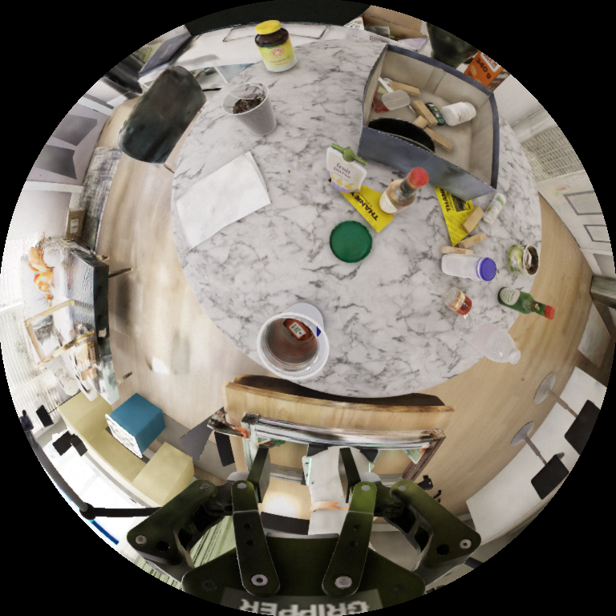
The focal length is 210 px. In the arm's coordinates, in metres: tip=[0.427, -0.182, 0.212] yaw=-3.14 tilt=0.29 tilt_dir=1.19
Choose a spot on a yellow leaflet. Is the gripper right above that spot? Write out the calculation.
Yellow leaflet: at (377, 221)
Where the gripper would land: (323, 328)
Gap right in the picture ≈ 0.103 m
Gap up in the picture ≈ 0.207 m
Picture right, in the arm's axes = (cos(yaw), sin(yaw)) = (cos(-3.14), sin(-3.14)) = (-1.000, -0.002)
Picture up, in the arm's axes = (-sin(yaw), cos(yaw)) = (0.002, -1.000)
Move = gap right × picture right + gap up × picture up = 0.103 × (-1.000, -0.002) + 0.207 × (0.002, -1.000) = (-0.103, -0.207) m
Target = tip + move = (0.427, -0.182) + (-0.103, -0.207) = (0.324, -0.389) m
Distance to move = √((-0.103)² + (-0.207)²) = 0.231 m
Lined up (within 0.02 m)? 0.231 ≥ 0.02, so no
